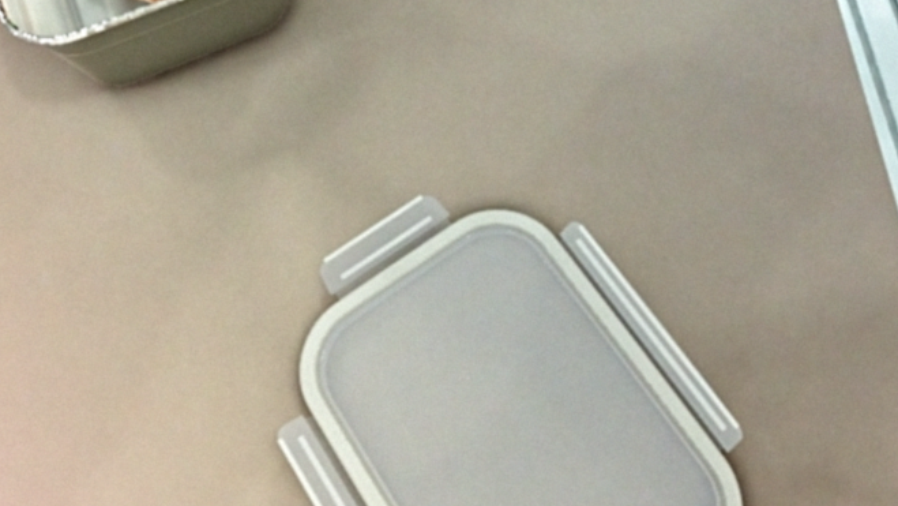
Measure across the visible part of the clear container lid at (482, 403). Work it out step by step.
True size: about 19.2 cm
Endpoints: (301, 358), (728, 465)
Size in the image = sqrt((728 - 301)^2 + (465 - 358)^2) = 440 px
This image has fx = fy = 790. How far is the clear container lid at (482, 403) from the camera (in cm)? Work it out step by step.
Depth = focal length * true size / size in the image = 790 * 19.2 / 440 = 34.5 cm
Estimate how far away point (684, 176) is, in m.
0.395
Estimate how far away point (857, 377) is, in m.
0.361
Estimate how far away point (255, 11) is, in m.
0.401
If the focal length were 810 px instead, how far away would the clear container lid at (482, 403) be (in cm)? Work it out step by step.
Depth = focal length * true size / size in the image = 810 * 19.2 / 440 = 35.3 cm
